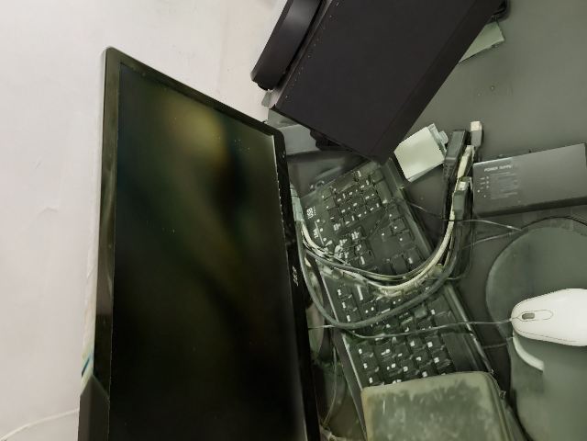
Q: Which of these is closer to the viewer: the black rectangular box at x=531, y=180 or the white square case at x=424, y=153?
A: The black rectangular box, I think.
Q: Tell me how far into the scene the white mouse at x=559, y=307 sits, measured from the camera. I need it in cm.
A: The camera is 53 centimetres from the white mouse at x=559, y=307.
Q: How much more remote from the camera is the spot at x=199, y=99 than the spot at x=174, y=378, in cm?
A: Around 19 centimetres deeper.
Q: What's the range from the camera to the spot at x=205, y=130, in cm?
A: 71 centimetres, roughly.
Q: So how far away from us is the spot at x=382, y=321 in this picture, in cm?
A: Roughly 67 centimetres from the viewpoint.
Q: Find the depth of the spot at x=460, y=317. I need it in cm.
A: It's 62 centimetres away.
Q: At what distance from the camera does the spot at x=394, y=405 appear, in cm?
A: 58 centimetres, roughly.
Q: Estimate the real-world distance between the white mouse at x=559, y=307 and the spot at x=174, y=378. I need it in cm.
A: They're about 39 centimetres apart.
